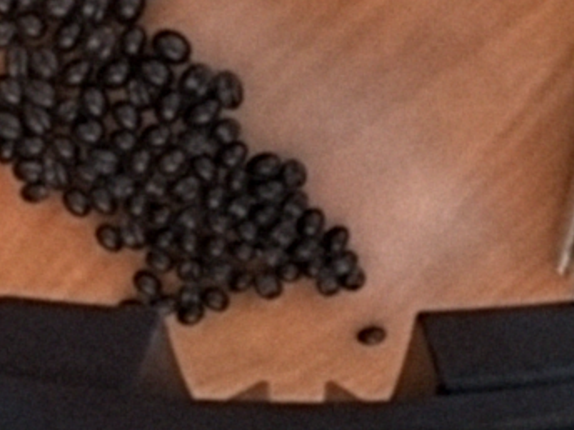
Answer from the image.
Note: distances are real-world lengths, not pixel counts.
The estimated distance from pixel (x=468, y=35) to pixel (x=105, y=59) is 83 millimeters.
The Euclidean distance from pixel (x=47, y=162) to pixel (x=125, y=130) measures 23 millimeters.
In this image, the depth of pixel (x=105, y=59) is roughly 122 millimeters.
